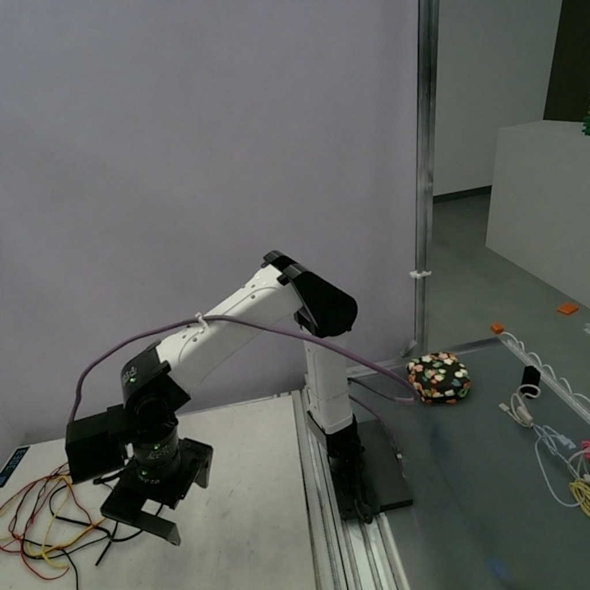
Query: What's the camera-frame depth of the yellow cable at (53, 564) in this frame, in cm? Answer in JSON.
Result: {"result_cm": 62.9}
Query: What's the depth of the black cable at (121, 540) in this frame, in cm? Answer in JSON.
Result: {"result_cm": 63.6}
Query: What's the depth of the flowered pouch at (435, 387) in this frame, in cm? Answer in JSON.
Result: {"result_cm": 79.0}
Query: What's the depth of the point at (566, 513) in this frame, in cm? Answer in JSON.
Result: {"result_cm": 58.6}
